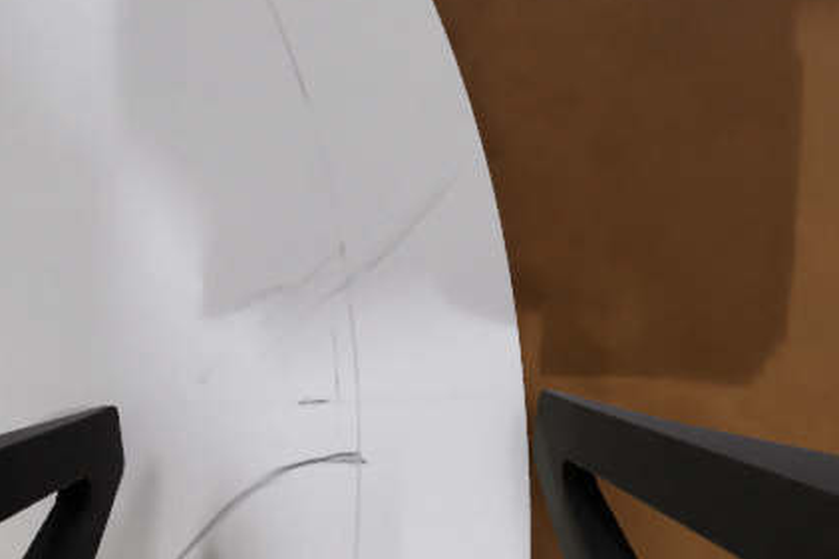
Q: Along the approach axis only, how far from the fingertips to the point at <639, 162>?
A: about 3.3 centimetres
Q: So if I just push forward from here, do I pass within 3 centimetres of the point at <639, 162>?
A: no
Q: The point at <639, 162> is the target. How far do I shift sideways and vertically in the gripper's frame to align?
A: right by 6.9 centimetres, up by 4.7 centimetres
